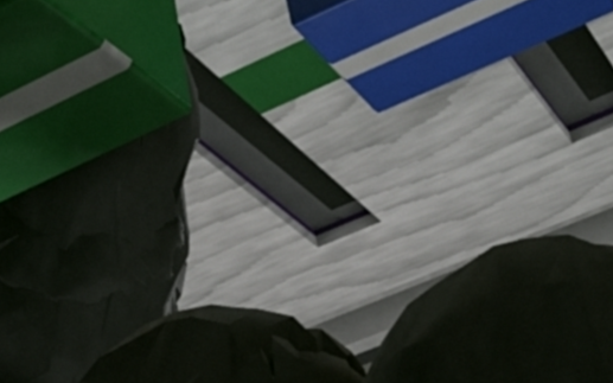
point <353, 320> or point <522, 144> farther away: point <353, 320>
point <513, 149> observed depth (cm): 20.8
point <521, 233> z-depth (cm): 22.8
camera depth of point <310, 100> (cm): 18.9
farther from viewpoint point <338, 356> vs point <142, 26>: point <142, 26>
